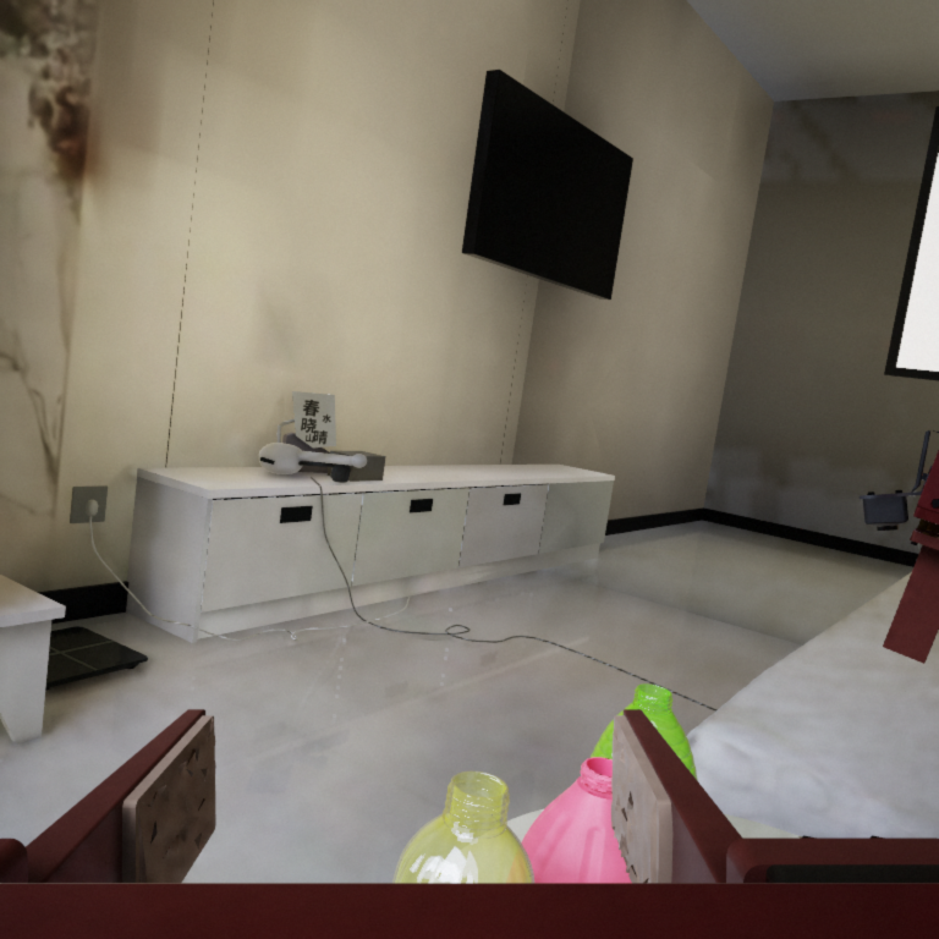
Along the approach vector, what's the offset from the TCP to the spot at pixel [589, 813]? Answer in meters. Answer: ~0.274 meters
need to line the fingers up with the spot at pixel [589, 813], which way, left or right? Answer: right
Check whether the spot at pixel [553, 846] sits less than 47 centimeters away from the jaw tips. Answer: yes
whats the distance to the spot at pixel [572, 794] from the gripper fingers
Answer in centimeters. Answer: ~32.1 centimeters
